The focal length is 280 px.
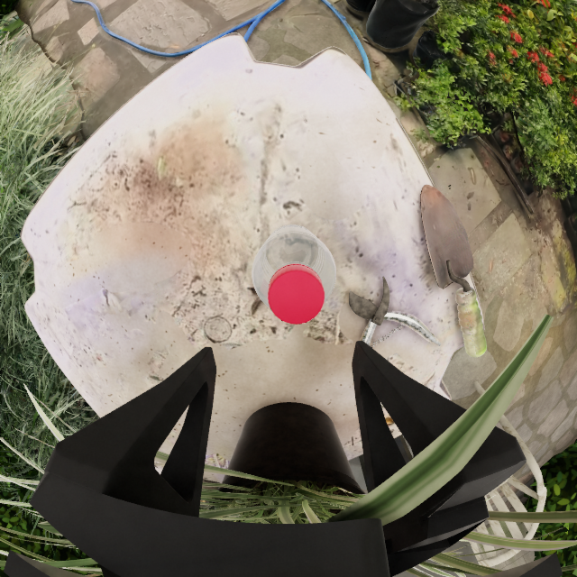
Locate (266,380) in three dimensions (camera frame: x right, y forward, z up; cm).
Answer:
(-3.2, 38.9, -13.3)

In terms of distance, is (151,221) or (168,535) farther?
(151,221)

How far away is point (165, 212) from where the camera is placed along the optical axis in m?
0.33

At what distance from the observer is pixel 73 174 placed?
305mm

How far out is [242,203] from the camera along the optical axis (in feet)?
1.06

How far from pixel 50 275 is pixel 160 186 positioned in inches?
10.10

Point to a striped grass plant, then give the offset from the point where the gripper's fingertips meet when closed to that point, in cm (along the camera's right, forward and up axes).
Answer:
(291,458), offset (0.6, 15.6, -15.9)

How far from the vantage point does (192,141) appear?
0.988 feet

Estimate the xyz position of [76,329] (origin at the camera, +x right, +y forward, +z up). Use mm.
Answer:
(-352, 370, -68)

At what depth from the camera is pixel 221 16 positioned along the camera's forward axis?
2.453 feet

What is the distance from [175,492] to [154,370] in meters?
0.37

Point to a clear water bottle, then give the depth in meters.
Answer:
(274, 257), 0.180 meters

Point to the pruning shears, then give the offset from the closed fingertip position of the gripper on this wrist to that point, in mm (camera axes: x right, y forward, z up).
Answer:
[357, 307], offset (91, 238, 3)

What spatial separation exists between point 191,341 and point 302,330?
15.5cm

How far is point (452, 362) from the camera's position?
3.805 feet

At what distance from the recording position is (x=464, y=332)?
0.34 metres

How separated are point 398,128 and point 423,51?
85.6cm

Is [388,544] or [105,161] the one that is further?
[105,161]

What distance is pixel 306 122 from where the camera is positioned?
296 mm

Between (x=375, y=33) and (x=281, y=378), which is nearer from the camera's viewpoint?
(x=281, y=378)

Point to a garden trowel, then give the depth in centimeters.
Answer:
[449, 262], 33.4 centimeters
